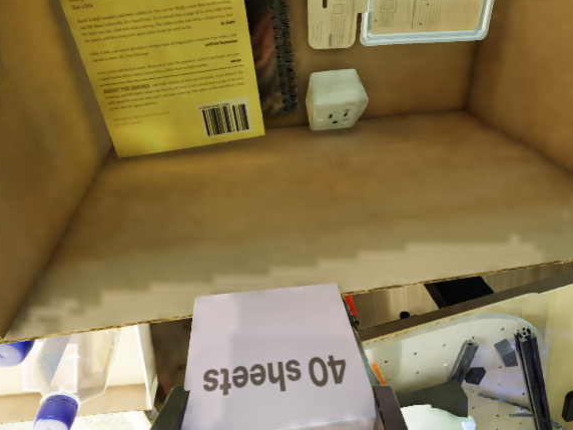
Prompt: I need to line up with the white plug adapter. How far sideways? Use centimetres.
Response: Right: 3.5 centimeters

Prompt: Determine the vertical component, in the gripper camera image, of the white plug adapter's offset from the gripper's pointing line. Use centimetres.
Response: Up: 13.0 centimeters

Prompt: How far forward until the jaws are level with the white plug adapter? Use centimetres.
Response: Roughly 25.4 centimeters

